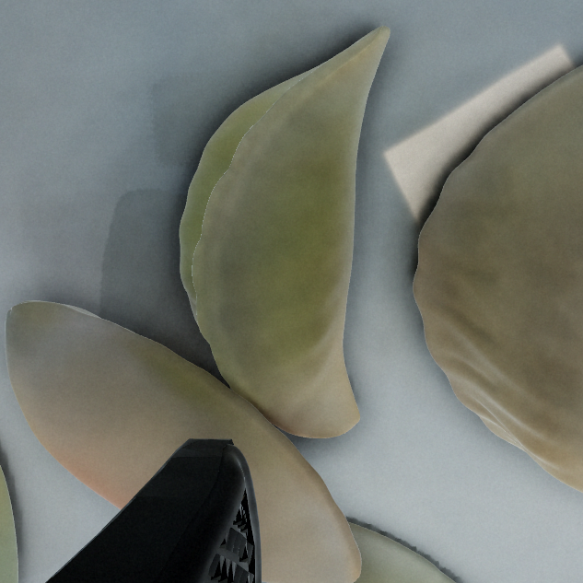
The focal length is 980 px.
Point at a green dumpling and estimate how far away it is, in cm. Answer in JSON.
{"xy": [264, 250], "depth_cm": 10.1}
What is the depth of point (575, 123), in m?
0.105
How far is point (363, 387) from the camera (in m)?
0.129
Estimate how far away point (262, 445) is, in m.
0.107
